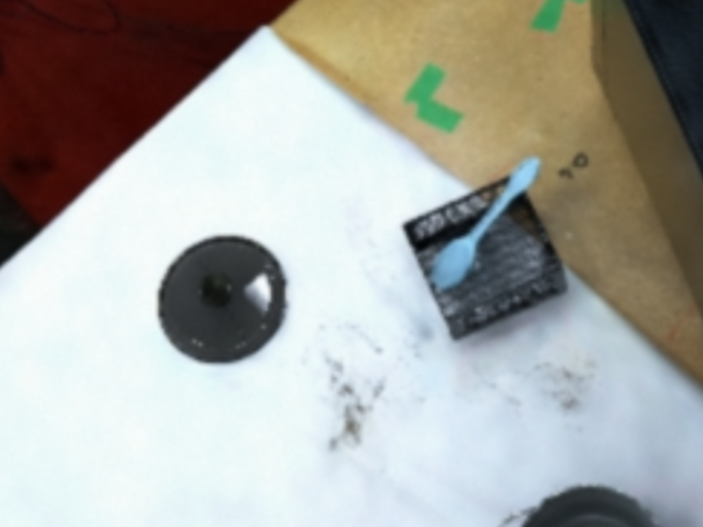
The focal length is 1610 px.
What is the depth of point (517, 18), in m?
1.522
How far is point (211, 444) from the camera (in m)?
1.442
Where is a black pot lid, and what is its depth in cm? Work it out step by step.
Pixel: (223, 275)
Endpoints: (159, 299), (287, 299)
Size in pixels = 287 - 159 = 128 px
Real size ~ 12.0 cm
Distance from the camera = focal length * real size / size in pixels = 1610 * 12.0 / 128 = 150.9 cm
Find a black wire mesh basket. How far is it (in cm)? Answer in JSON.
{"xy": [456, 326], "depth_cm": 139.2}
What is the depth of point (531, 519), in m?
1.312
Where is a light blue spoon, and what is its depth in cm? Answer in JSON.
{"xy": [462, 260], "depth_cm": 143.1}
